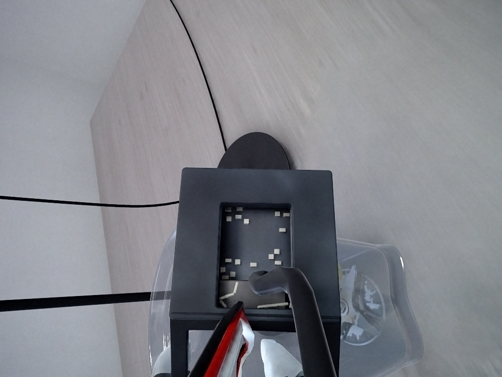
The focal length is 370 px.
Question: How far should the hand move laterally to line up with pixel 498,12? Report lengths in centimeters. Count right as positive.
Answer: 22.5

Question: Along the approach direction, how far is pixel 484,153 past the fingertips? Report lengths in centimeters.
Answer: 13.8

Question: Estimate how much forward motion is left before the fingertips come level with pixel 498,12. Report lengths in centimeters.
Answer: 15.3

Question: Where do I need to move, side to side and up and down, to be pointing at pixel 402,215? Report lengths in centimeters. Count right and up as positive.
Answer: [15.8, 4.0]

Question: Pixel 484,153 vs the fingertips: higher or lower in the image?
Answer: higher

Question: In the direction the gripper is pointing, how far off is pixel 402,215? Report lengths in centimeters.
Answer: 18.1

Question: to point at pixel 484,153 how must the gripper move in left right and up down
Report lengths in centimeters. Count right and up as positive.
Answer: [20.9, 10.1]

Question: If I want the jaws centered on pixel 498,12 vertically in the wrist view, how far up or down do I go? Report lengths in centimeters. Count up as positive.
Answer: 22.6

